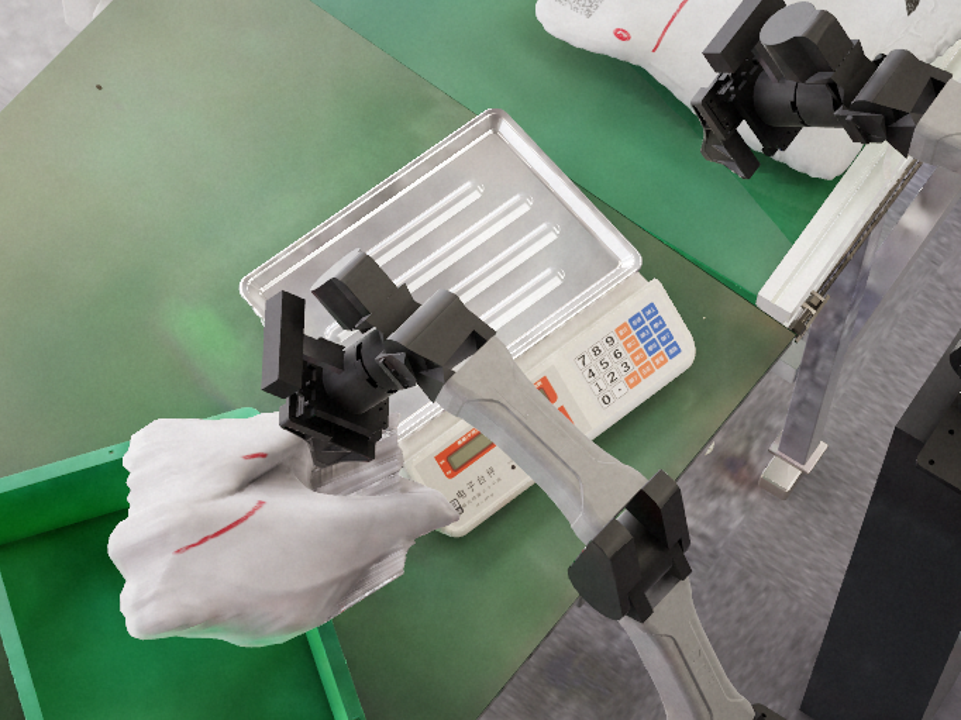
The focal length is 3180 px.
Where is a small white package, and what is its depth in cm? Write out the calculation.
Location: (217, 554)
Opposite edges: (109, 538), (459, 517)
Apparent size = √((459 − 109)² + (538 − 517)²) = 351 px
Real size ≈ 32.6 cm
Depth = focal length × real size ÷ apparent size = 3180 × 32.6 ÷ 351 = 295.4 cm
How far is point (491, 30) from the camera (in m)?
3.459
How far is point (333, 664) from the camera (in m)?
2.912
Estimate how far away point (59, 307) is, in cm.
321.2
